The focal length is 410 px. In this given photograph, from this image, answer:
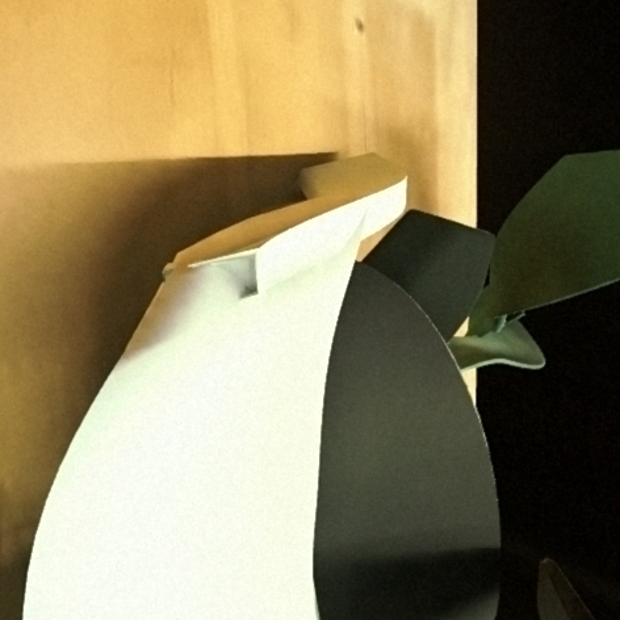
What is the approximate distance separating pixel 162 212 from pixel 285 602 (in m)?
0.08

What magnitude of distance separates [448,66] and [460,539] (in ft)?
0.75

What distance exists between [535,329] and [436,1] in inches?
16.84

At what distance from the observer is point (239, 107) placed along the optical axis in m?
0.11

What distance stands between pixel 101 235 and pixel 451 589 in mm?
113

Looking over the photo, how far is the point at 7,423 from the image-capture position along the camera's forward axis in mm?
93

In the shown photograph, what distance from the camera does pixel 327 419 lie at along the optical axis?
8.9cm

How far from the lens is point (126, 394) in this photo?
4.7 centimetres

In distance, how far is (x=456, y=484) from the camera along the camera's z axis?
94mm

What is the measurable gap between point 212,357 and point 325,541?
6.2 cm

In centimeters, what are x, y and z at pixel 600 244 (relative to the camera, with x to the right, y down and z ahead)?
(11.5, -2.8, 14.6)

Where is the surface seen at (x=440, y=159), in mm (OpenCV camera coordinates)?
(79, -94, 222)

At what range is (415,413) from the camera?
9.0cm

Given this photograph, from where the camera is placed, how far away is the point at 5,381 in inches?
3.58

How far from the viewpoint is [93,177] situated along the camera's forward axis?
0.299 ft

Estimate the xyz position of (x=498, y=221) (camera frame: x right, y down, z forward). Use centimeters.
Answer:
(25.4, -12.8, 50.4)

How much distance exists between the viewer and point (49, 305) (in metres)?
0.09

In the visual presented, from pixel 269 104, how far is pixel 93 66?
0.05 m
